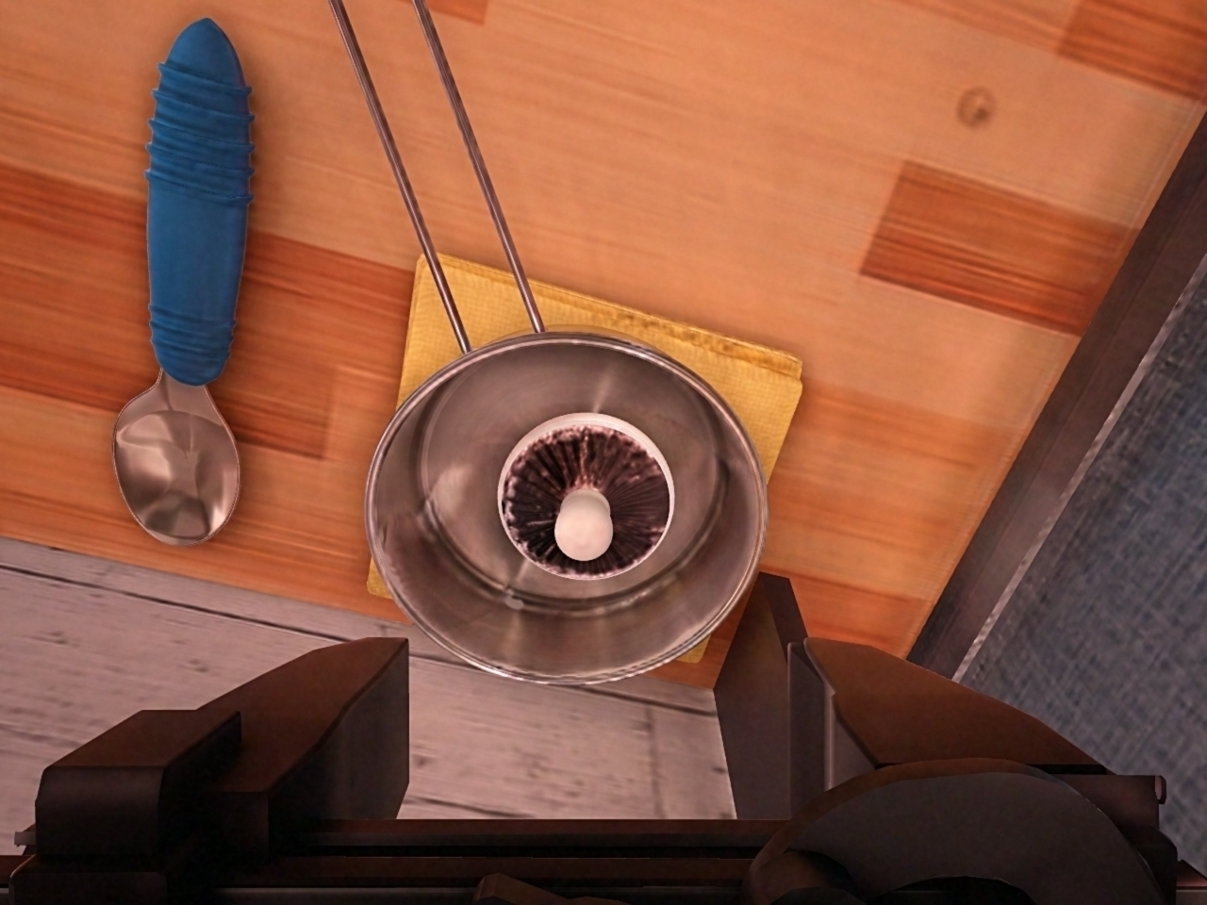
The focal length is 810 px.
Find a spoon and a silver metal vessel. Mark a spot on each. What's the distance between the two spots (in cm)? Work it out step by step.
Spoon: at (193, 466), depth ≈ 23.1 cm
Silver metal vessel: at (595, 626), depth ≈ 23.8 cm
Offset across the image ≈ 12.5 cm
Depth offset = 23.8 - 23.1 = 0.7 cm
Straight-line distance = √(offset across the image² + depth offset²) = √(12.5² + 0.7²) = 12.5 cm
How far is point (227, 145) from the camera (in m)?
0.185
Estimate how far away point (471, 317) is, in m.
0.209
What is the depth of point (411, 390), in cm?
21.7
